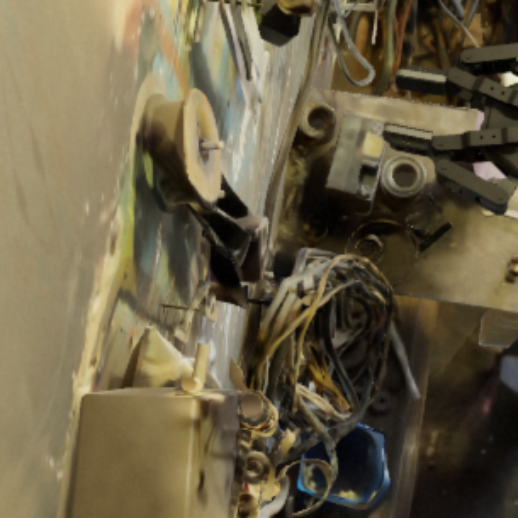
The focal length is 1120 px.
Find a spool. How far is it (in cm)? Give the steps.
Location: (182, 155)
Opposite edges: (176, 100), (186, 203)
Span in the image = sqrt((186 - 176)**2 + (203 - 100)**2) = 103 px
True span ~ 6.3 cm
Distance from the camera = focal length * true span / span in the image = 1120 * 6.3 / 103 = 68.5 cm
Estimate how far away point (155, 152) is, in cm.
65.9
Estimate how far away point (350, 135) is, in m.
1.543
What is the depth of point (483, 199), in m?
0.813
